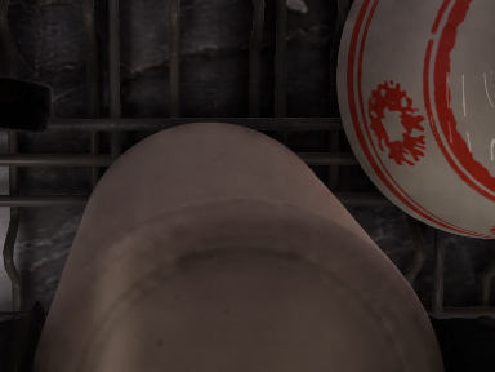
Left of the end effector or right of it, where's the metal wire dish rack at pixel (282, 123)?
Right
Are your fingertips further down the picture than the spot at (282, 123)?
Yes
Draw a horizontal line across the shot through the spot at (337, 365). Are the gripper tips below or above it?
Above
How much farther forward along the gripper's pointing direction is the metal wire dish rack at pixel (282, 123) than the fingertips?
0.115 metres
